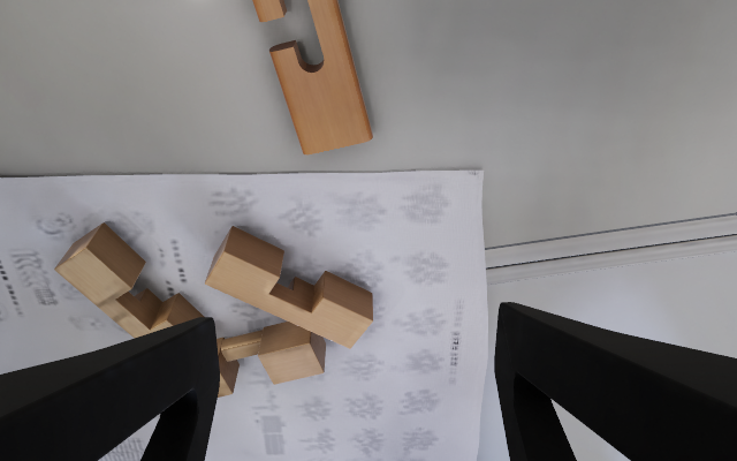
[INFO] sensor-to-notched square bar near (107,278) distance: 254 mm
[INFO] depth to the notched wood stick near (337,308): 263 mm
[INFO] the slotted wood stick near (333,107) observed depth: 228 mm
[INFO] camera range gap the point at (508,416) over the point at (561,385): 25 mm
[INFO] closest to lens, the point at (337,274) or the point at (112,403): the point at (112,403)
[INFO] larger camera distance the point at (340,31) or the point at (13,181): the point at (13,181)
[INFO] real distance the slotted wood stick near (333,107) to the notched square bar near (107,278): 116 mm
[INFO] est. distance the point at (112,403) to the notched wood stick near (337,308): 193 mm
